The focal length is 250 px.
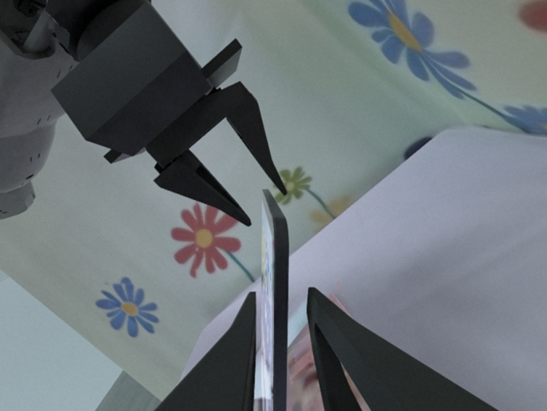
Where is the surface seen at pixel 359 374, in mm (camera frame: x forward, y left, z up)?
(67, -20, -41)

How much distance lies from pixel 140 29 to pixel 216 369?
98 mm

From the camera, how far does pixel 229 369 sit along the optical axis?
6.2cm

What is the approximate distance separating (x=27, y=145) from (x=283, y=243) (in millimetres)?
302

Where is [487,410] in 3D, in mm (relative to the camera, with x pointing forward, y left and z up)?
(51, -37, -36)

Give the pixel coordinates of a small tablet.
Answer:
(275, 342)

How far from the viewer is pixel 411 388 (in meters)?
0.056

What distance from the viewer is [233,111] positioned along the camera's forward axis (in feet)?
0.478

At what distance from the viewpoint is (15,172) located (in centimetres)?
26.4

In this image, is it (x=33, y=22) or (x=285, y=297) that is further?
(x=33, y=22)

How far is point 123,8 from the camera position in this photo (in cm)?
12.4

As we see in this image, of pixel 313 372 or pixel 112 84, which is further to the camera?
pixel 313 372

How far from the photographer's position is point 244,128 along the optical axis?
0.502 ft

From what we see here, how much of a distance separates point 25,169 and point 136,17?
31.8cm

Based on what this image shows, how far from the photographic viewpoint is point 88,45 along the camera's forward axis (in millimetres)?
126

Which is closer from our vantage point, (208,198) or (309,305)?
(309,305)

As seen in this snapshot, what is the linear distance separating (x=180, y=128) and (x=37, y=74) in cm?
11.8

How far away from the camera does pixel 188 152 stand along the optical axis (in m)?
0.195
